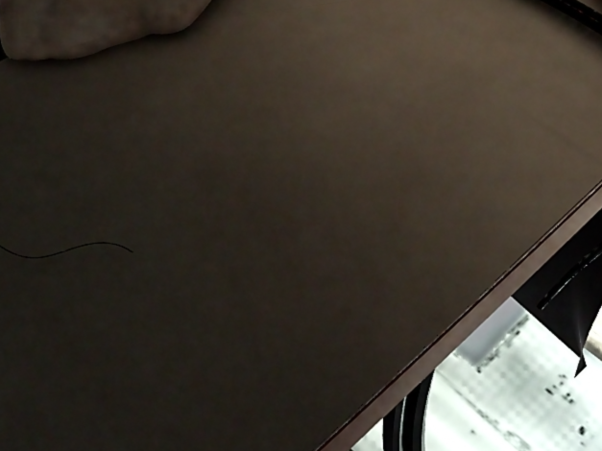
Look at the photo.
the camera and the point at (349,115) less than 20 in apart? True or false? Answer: True
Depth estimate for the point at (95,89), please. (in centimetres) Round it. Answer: 26
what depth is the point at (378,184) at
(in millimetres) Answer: 242
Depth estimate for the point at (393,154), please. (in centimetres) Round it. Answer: 25
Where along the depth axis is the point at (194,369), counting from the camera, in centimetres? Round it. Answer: 21
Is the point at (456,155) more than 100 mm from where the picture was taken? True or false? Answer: True
